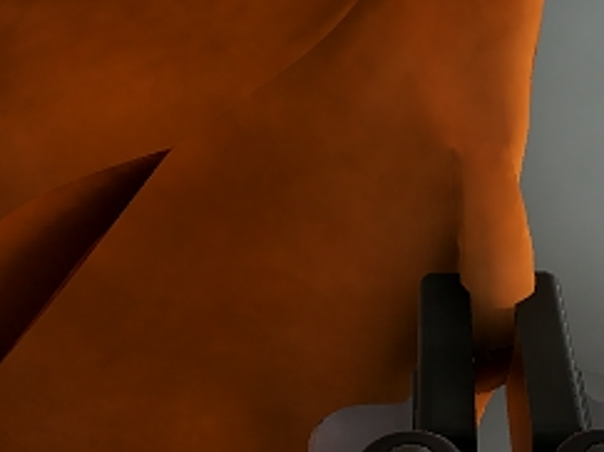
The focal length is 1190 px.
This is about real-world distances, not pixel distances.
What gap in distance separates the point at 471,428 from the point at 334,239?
50mm

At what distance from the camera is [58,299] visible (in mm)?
179

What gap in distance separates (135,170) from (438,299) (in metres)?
0.053

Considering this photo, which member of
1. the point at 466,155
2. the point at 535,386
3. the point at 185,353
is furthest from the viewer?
the point at 185,353

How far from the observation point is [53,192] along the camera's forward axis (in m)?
0.175

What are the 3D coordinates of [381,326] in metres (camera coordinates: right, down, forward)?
(0.011, 0.014, 0.171)

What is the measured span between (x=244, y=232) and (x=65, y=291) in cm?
2.7

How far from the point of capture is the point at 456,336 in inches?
5.81

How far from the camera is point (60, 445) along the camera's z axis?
0.633ft

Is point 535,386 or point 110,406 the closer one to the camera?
point 535,386

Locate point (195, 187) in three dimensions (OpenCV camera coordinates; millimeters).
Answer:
(-16, -6, 179)

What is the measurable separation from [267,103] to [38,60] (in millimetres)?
35

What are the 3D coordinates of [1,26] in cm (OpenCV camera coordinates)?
(-4.6, -3.1, 18.9)

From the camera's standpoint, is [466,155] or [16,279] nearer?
[466,155]

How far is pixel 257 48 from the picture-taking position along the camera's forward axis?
184mm

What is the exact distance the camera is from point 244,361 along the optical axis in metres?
0.183

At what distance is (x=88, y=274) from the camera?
17.8 cm

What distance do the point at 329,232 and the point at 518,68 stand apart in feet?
0.119

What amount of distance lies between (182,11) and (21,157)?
3.5cm

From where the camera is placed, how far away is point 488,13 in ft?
0.550

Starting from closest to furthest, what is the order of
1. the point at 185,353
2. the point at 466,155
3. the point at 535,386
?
1. the point at 535,386
2. the point at 466,155
3. the point at 185,353

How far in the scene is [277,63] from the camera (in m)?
0.179

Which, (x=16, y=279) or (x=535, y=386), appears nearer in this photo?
(x=535, y=386)
